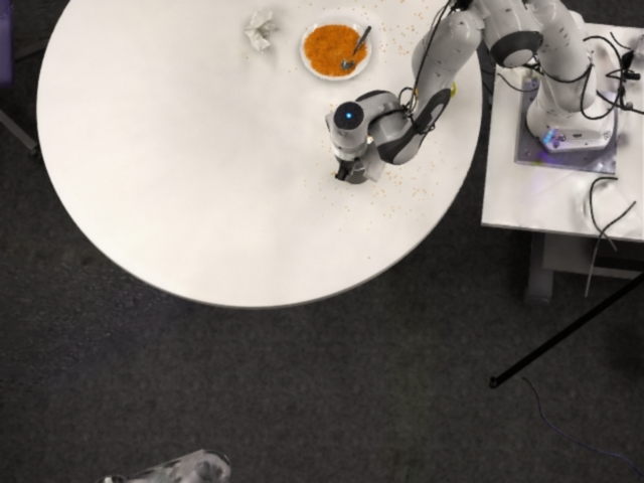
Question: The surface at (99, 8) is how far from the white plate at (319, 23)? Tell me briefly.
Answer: Roughly 0.61 metres in a straight line.

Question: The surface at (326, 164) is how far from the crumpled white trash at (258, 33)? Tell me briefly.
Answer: Roughly 0.42 metres in a straight line.

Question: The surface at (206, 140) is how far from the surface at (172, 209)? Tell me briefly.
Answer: Roughly 0.21 metres in a straight line.

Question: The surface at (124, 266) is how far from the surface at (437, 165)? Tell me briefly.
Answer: Roughly 0.86 metres in a straight line.

